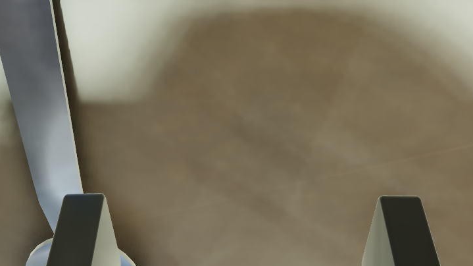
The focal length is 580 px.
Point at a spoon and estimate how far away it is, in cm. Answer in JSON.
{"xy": [52, 128], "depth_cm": 13.3}
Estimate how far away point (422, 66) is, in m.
0.132
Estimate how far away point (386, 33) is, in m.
0.126
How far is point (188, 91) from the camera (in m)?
0.136
